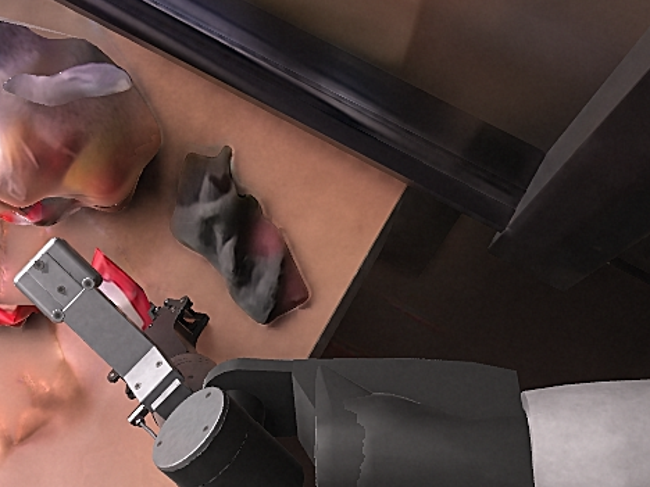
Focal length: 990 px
**So how far away from us is the surface at (242, 20) in this picture?**
34.2 inches.

**how far is it the gray cloth located at (211, 200) to the plastic bag located at (64, 115)**
5.8 inches.

**Would you say the plastic bag located at (64, 115) or the surface at (439, 206) is farther from the camera?**
The surface at (439, 206).

